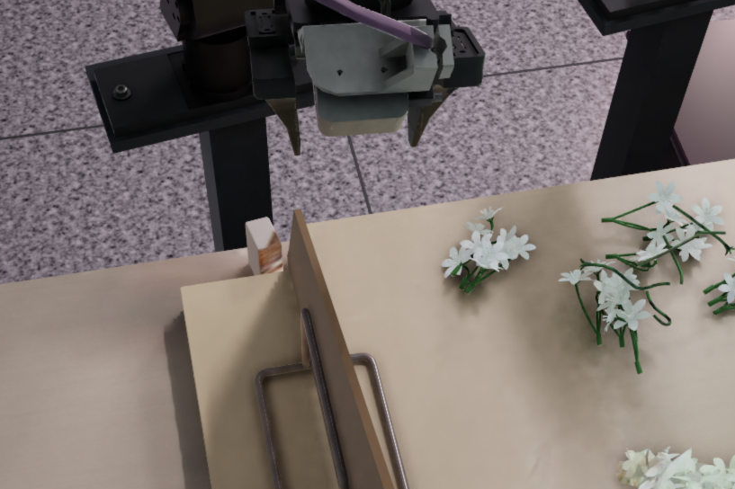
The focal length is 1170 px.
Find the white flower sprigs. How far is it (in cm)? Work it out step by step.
Location: (488, 255)
Edge pixels: (450, 274), (515, 226)
Size in the image = √((515 − 450)² + (274 − 226)²) = 81 px
Real size ≈ 6.6 cm
Depth = focal length × real size ÷ size in the image = 1170 × 6.6 ÷ 81 = 95.3 cm
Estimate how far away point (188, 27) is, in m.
0.91
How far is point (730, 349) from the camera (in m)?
0.89
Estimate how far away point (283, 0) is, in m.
0.64
